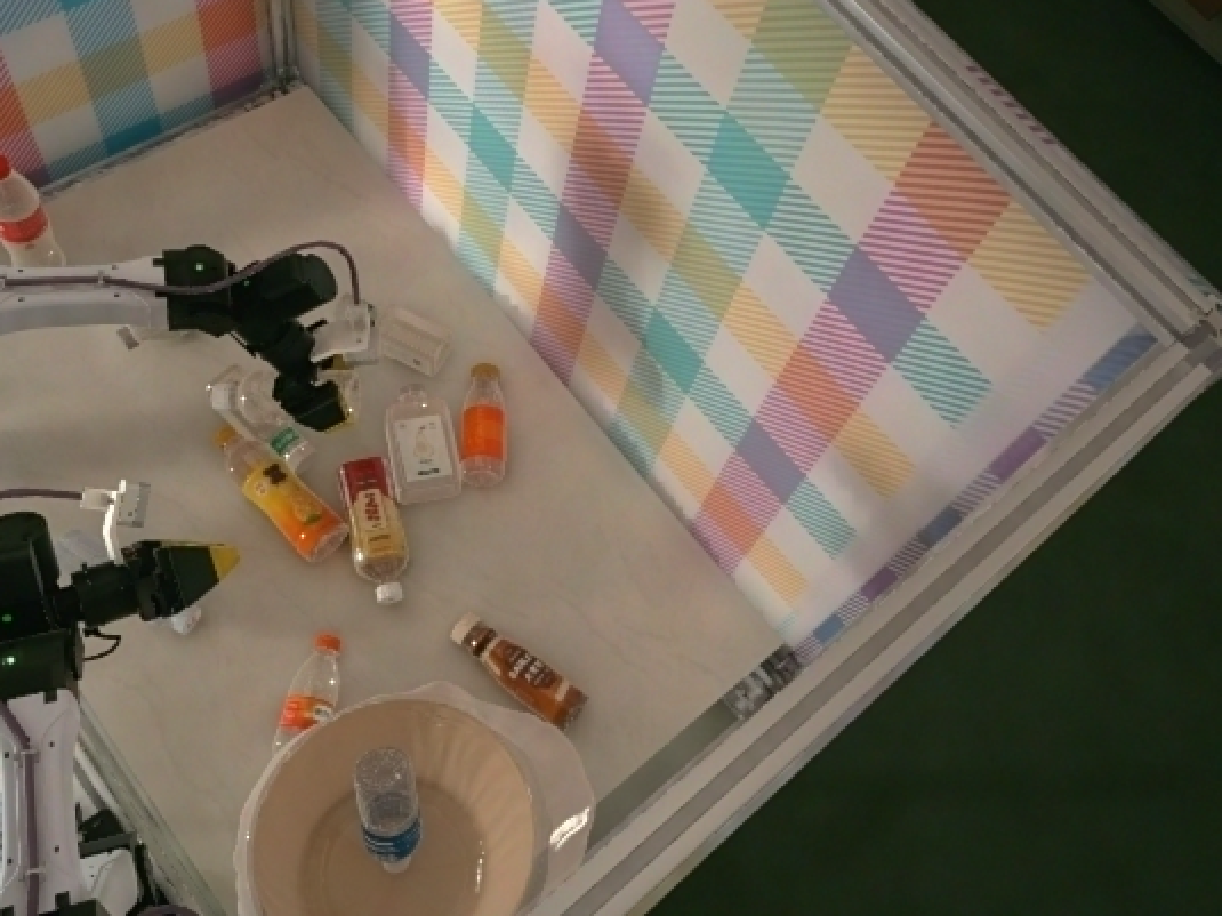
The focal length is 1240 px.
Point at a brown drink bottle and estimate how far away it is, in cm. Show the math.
Pixel: (544, 679)
Edges: (466, 630), (577, 715)
Apparent size = √((577 − 466)² + (715 − 630)²) = 140 px
Actual size ≈ 17.3 cm
Depth = focal length × actual size / apparent size = 1240 × 17.3 / 140 = 153.2 cm
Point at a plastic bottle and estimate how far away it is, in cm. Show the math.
Pixel: (378, 802)
Edges: (358, 810), (417, 802)
Apparent size = √((417 − 358)² + (810 − 802)²) = 60 px
Actual size ≈ 6.1 cm
Depth = focal length × actual size / apparent size = 1240 × 6.1 / 60 = 126.1 cm
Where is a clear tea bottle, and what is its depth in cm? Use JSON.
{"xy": [403, 330], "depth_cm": 167.3}
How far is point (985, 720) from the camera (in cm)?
244.1
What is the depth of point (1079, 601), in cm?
260.6
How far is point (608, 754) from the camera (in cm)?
151.9
